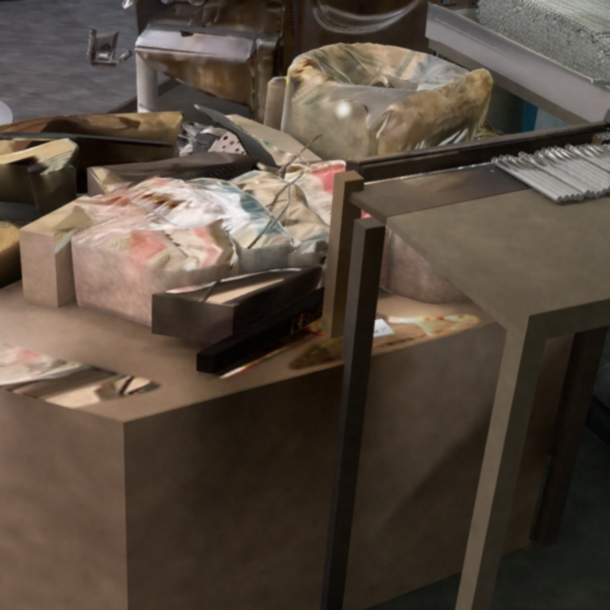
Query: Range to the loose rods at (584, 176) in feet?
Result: It's roughly 5.0 feet from the lens.
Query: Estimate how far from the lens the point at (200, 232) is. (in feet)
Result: I'd estimate 5.1 feet.
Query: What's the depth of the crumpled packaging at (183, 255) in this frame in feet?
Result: It's about 4.9 feet away.
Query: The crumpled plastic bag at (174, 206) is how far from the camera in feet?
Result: 5.2 feet or so.
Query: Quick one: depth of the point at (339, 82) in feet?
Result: I'd say 6.0 feet.
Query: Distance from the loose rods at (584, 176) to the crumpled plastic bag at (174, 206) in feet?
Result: Roughly 1.9 feet in a straight line.
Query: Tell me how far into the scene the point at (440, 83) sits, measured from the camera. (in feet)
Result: It's about 6.2 feet away.
